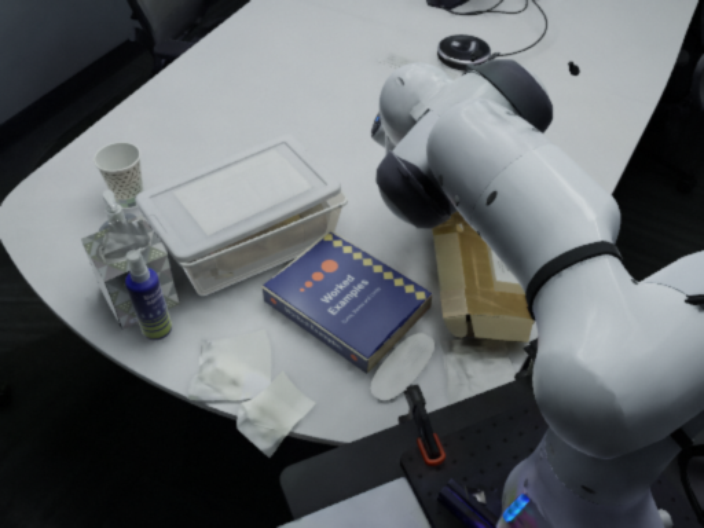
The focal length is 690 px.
Which would the camera see as farther away: the spot at x=626, y=190 or the blue spray bottle at x=151, y=293? The spot at x=626, y=190.
Along the viewing direction, how far away is the book at x=336, y=310? 1180 mm.
What's the camera depth reading for the white container lid at x=178, y=241? 1165 mm.
Is the white paper at x=246, y=197 nearer than 2000 mm to the camera or not? Yep.
The crumpled white tissue at x=272, y=410 vs the white lidded plastic container at x=267, y=255, which is nearer the lens? The crumpled white tissue.
What is the Euclidean distance between the spot at x=508, y=312 and the blue spray bottle at x=151, y=293? 591 mm.
